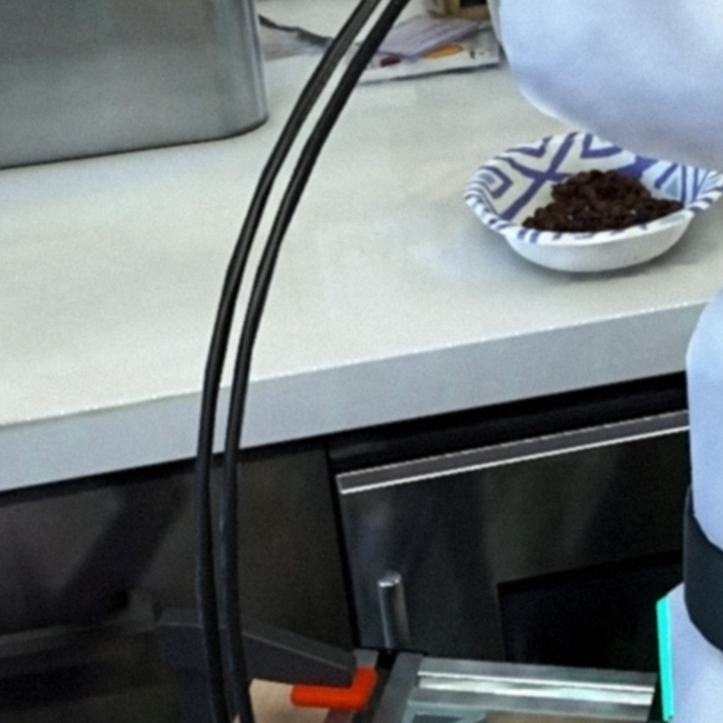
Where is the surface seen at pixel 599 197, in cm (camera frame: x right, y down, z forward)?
(14.2, -9.8, 133.6)

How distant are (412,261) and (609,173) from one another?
13.4 centimetres

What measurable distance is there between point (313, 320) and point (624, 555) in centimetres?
21.7

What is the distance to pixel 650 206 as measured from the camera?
130.6cm

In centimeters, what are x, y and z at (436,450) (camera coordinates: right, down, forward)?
(4.1, 4.9, 123.3)

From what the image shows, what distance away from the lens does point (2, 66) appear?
4.800 feet

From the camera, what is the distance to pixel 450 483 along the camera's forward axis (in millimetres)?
1205

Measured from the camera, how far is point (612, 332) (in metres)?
1.23

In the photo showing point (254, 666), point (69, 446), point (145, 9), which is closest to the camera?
point (254, 666)

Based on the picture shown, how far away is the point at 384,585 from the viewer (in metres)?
1.18

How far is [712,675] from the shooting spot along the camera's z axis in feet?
2.82

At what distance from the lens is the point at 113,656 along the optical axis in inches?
50.72

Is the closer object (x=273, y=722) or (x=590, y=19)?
(x=590, y=19)

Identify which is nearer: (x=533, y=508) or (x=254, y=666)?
(x=254, y=666)

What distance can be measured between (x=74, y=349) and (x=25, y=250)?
0.480 ft

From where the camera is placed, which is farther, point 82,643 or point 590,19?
point 82,643

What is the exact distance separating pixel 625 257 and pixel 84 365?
30.9 cm

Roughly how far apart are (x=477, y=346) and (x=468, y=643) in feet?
0.56

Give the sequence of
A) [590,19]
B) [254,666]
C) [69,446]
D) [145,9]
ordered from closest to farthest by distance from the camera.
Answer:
[590,19], [254,666], [69,446], [145,9]

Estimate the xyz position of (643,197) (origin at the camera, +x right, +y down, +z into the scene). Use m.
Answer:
(0.167, -0.098, 1.329)

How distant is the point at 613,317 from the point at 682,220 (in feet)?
0.22

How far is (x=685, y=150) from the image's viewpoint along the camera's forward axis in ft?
2.60

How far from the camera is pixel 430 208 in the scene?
53.83 inches
